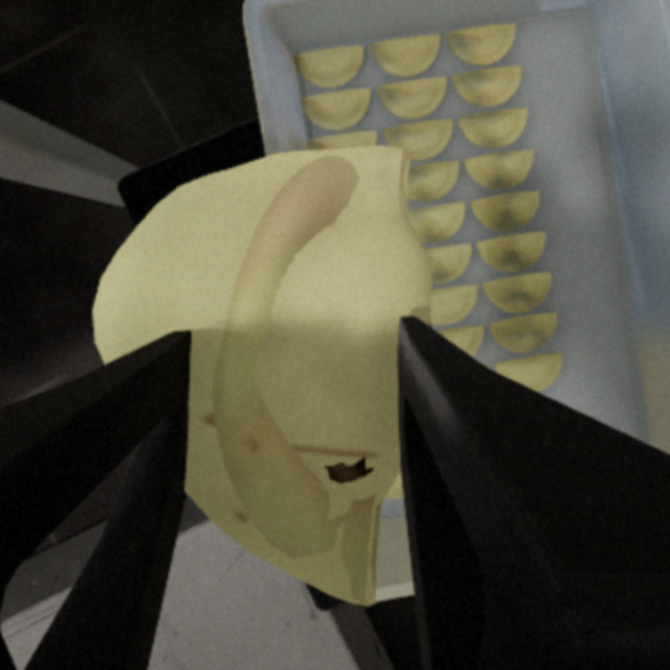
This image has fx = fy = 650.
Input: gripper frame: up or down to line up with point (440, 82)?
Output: For pointing at point (440, 82), the required vertical shift in the gripper's frame is down.
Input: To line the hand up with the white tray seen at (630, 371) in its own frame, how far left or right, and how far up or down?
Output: The alignment correction needed for the white tray seen at (630, 371) in the end effector's frame is 21.6 cm to the right and 22.4 cm down.
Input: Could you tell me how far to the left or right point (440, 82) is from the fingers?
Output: Roughly 7.2 cm to the right for point (440, 82).
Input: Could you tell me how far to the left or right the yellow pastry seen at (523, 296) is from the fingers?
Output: Roughly 13.1 cm to the right for the yellow pastry seen at (523, 296).
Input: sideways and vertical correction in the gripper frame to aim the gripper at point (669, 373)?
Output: In gripper coordinates, pointing the fingers straight at point (669, 373) calls for a shift of 22.9 cm to the right and 20.7 cm down.
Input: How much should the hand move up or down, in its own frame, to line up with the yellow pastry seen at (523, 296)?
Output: The up/down move of the end effector in its own frame that lines it up with the yellow pastry seen at (523, 296) is 16.6 cm down.
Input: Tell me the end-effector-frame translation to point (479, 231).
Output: Measured from the fingertips in the gripper frame, point (479, 231) lies 10.2 cm to the right, 12.9 cm down and 33.3 cm forward.
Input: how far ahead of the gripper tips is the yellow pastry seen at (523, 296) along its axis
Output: About 30.2 cm, forward only.
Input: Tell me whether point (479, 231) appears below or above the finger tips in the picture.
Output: Point (479, 231) appears above the finger tips in the picture.
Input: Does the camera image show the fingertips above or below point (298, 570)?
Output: In the camera image, the fingertips are above point (298, 570).
